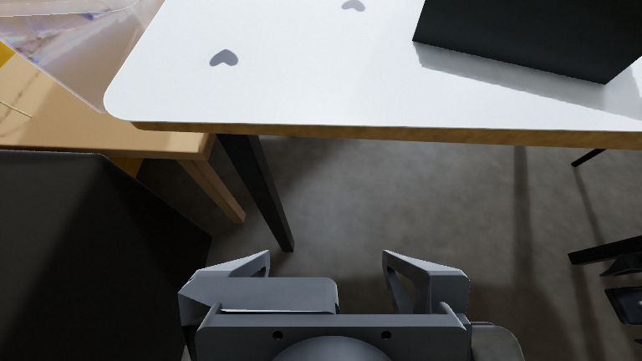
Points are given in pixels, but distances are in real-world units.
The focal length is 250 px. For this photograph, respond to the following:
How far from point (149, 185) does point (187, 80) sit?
3.196 ft

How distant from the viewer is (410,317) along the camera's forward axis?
0.094 m

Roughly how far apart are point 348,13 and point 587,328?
1159 mm

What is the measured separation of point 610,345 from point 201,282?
4.061 ft

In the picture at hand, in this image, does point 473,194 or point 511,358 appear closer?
point 511,358

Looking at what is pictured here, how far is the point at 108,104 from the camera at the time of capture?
0.225 metres

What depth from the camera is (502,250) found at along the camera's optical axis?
89.7 cm

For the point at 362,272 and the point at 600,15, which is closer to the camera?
the point at 600,15

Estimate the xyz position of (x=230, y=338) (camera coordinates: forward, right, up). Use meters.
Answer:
(0.091, -0.034, -0.058)

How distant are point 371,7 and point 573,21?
0.647 feet

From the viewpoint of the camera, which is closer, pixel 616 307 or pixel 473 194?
pixel 616 307

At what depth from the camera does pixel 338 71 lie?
24.9 cm

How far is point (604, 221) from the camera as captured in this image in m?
0.951

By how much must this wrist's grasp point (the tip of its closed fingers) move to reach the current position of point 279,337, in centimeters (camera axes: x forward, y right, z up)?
(-10.4, -2.0, 0.3)

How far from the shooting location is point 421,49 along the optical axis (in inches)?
10.50

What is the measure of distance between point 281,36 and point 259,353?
294 millimetres

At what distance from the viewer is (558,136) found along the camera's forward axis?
8.84 inches

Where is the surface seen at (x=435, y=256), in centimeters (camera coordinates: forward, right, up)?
(88.5, 41.4, -27.3)

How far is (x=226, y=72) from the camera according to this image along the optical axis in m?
0.247

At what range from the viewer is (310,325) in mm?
90

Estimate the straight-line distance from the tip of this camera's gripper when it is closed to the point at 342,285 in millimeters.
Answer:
709

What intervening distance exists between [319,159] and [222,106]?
0.863 metres

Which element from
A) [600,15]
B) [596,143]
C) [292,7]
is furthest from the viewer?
[292,7]

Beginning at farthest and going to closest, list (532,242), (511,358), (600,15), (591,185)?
(591,185)
(532,242)
(511,358)
(600,15)

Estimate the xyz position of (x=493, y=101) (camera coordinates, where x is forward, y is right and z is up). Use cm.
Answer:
(23.0, 16.1, 7.4)

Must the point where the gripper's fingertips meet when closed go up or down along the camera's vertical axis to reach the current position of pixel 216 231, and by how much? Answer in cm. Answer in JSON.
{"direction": "down", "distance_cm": 13.2}

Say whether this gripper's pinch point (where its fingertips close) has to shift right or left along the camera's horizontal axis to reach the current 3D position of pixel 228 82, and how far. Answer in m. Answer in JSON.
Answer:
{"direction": "left", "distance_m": 0.094}
